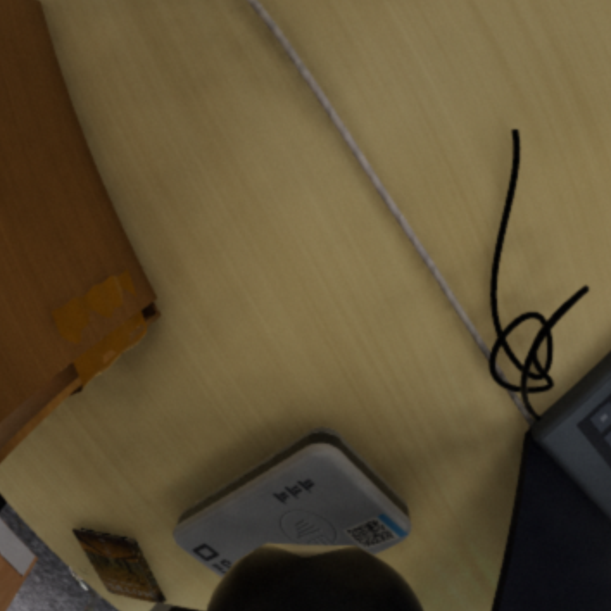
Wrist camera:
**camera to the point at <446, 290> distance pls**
18.4 cm

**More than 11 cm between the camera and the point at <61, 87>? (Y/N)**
Y

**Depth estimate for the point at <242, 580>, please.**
7.4 cm

